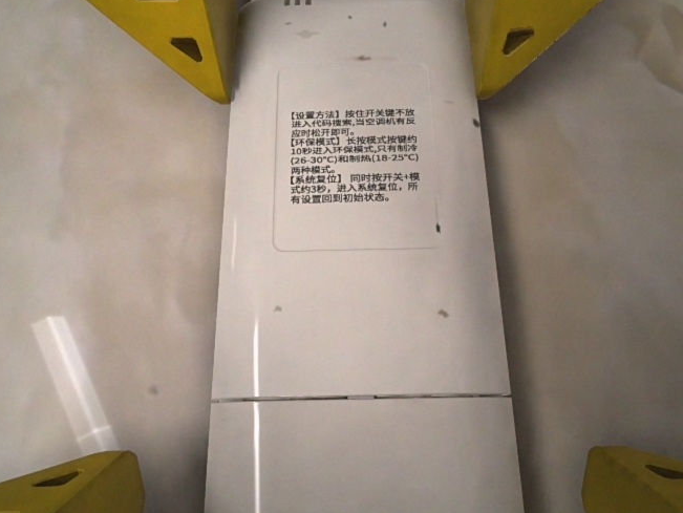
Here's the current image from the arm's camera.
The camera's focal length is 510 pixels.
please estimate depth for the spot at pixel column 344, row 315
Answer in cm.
About 9.1 centimeters.

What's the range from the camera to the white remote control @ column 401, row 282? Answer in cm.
About 9.2 centimeters.

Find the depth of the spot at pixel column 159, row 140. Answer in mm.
About 125 millimeters.

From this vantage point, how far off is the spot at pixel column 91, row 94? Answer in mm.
About 129 millimeters.

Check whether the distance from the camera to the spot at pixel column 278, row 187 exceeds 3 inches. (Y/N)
Y.

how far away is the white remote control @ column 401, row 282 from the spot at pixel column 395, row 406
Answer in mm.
About 22 millimeters.

